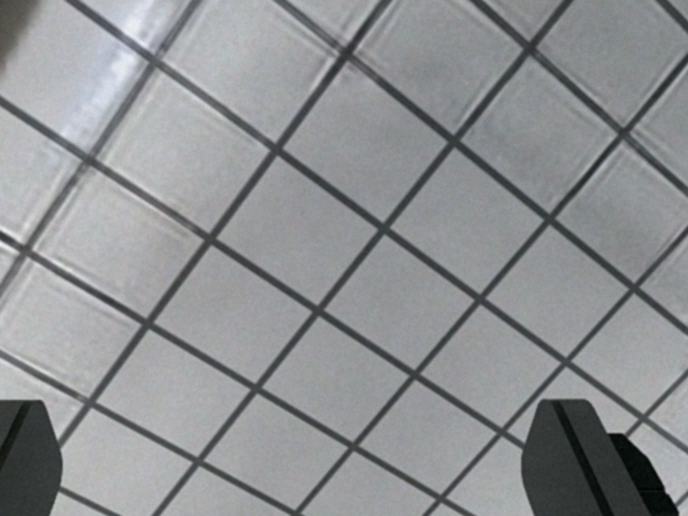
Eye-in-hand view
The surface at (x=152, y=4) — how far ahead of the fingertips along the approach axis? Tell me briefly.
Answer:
Around 12 cm to go.
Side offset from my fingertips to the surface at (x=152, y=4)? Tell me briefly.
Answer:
Probably 4 cm to the left.
